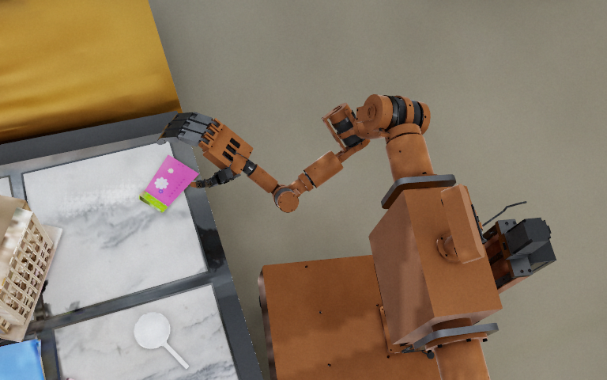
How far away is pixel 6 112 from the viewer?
2280mm

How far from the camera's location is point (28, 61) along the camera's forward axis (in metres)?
2.392

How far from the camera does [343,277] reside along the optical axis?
2233mm

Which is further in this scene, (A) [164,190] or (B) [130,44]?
(B) [130,44]

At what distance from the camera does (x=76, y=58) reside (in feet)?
7.992

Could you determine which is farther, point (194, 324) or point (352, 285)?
point (352, 285)

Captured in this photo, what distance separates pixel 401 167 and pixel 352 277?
863 mm

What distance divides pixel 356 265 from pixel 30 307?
1138mm

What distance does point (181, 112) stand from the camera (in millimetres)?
2417

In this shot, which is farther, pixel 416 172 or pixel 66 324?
pixel 66 324

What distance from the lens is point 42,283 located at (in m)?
1.967

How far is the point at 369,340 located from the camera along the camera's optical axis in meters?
2.147

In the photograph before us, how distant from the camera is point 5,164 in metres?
2.188

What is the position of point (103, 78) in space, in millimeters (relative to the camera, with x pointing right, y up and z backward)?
(-811, 450, -2419)

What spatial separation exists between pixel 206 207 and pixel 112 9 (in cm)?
102.9

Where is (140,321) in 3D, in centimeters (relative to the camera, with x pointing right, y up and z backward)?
(-53.4, -43.1, -195.4)

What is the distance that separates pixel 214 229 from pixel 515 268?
1.133 metres
